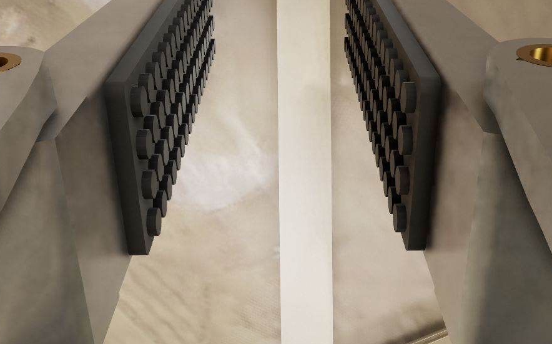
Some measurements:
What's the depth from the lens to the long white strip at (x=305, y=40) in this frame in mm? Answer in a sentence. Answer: Seen from the camera, the long white strip at (x=305, y=40) lies at a depth of 178 millimeters.
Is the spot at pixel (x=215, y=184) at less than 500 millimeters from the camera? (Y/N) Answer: Y
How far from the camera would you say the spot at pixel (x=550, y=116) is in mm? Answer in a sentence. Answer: The spot at pixel (x=550, y=116) has a depth from the camera of 39 millimeters.
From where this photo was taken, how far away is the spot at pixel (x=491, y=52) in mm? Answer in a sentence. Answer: The camera sees the spot at pixel (x=491, y=52) at a depth of 51 millimeters.
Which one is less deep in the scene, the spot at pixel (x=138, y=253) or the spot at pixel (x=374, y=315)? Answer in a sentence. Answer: Between the spot at pixel (x=138, y=253) and the spot at pixel (x=374, y=315), the lens is nearest to the spot at pixel (x=138, y=253).
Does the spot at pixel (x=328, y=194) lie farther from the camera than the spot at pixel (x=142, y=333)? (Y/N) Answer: N
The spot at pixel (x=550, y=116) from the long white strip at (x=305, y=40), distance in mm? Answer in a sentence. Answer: The distance of the spot at pixel (x=550, y=116) from the long white strip at (x=305, y=40) is about 143 millimeters.
